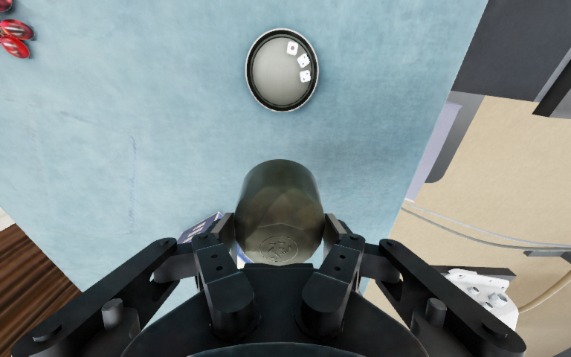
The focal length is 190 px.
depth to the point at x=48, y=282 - 0.600 m.
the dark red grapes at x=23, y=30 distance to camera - 0.197 m.
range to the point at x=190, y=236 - 0.322 m.
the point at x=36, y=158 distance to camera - 0.281 m.
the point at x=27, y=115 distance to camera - 0.250 m.
